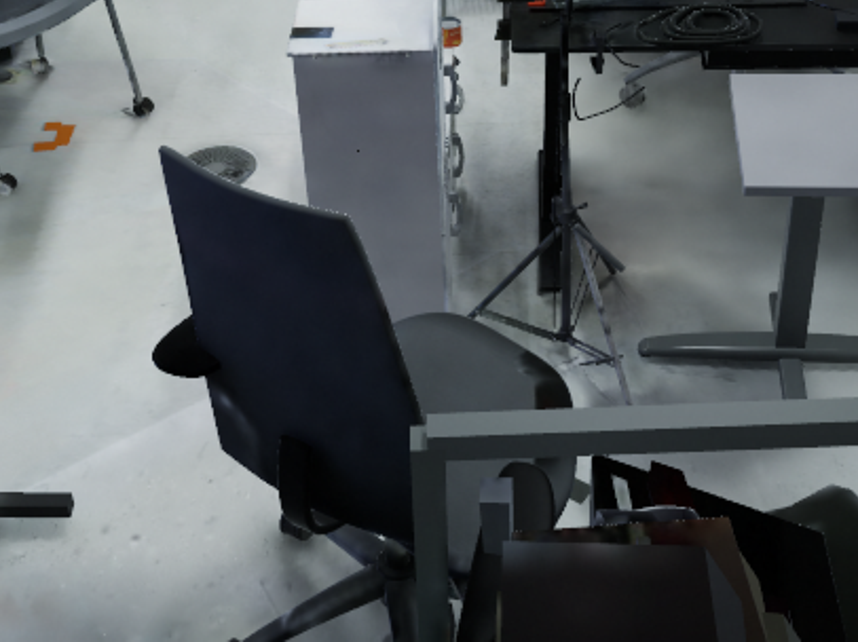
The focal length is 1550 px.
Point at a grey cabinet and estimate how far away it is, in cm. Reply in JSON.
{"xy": [446, 286], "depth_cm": 348.8}
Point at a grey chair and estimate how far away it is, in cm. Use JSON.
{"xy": [292, 355], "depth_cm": 239.9}
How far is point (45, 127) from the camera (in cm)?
461.1
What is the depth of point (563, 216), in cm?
336.6
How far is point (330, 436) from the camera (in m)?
2.457
